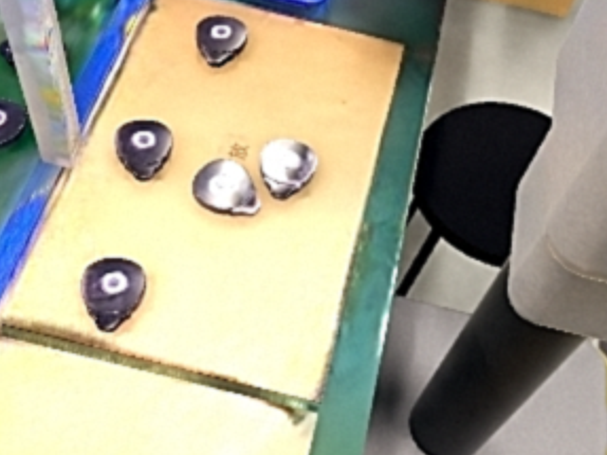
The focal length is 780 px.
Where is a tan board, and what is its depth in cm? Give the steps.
Location: (214, 282)
Edges: (80, 154), (362, 224)
Size in pixels = sqrt((362 - 80)^2 + (224 - 154)^2) = 291 px
True size ≈ 35.3 cm
Depth = focal length * true size / size in pixels = 780 * 35.3 / 291 = 94.6 cm
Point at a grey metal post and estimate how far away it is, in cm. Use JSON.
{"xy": [58, 134], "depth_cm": 88.5}
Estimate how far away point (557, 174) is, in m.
0.664
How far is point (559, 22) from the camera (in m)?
2.288
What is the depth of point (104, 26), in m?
1.069
